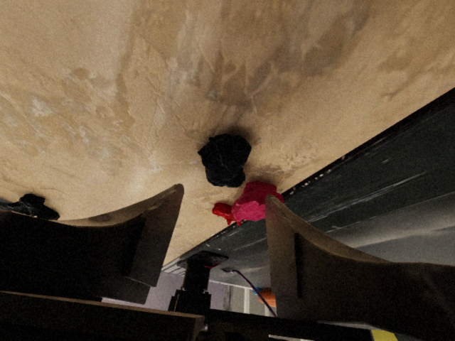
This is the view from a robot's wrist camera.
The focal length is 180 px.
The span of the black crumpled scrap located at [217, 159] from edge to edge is 0.037 meters.
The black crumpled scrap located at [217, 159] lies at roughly 0.147 meters from the camera.
